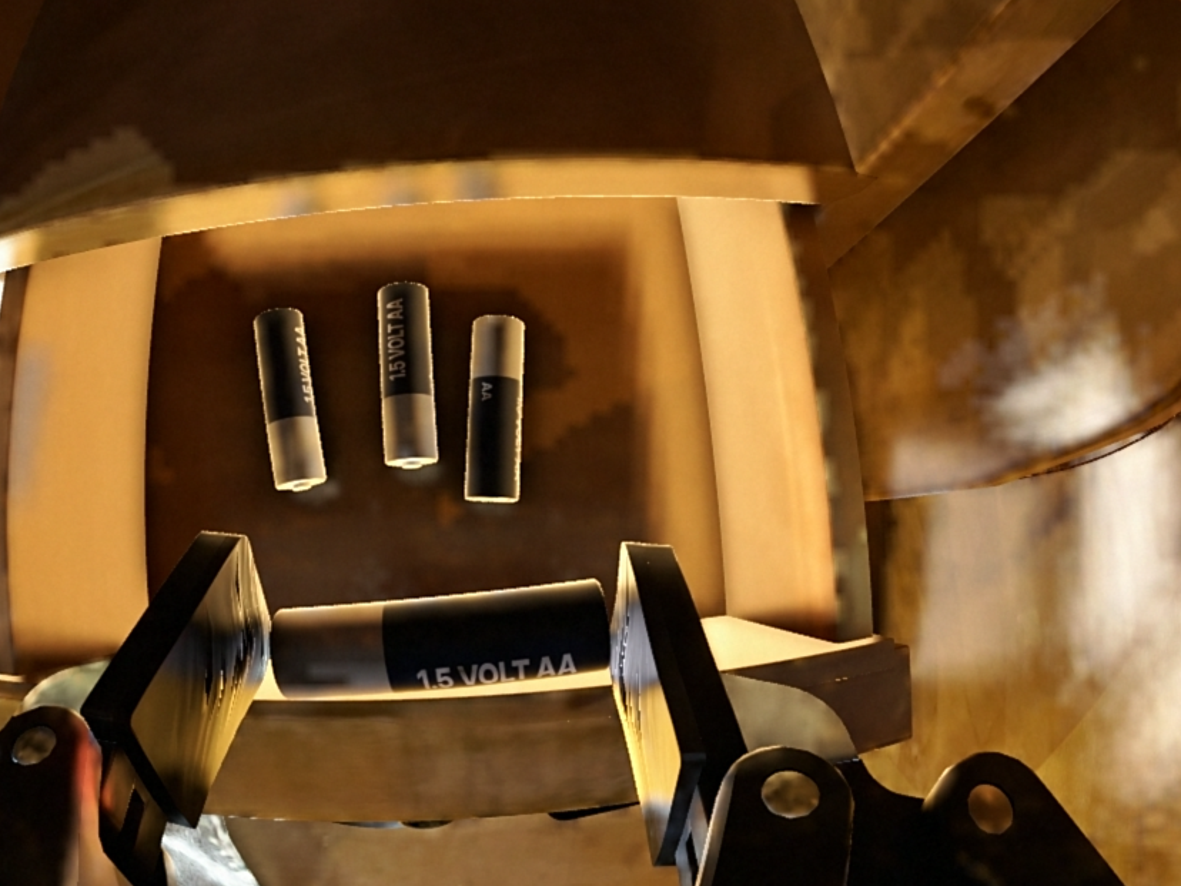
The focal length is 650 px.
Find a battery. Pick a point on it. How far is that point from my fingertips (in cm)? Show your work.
Where the fingertips would meet: at (439, 580), depth ≈ 9.4 cm
Battery: at (579, 647), depth ≈ 8.9 cm
Forward = object depth - fingertip depth = 8.9 - 9.4 = -0.5 cm
Right of the fingertips ≈ 2.0 cm
Down from the fingertips ≈ 0.8 cm
Straight-line distance = √(forward² + right² + down²) = √((-0.5)² + 2.0² + 0.8²) = 2.2 cm
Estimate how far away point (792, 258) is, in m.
0.126
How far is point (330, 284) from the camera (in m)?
0.188
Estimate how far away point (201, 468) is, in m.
0.178
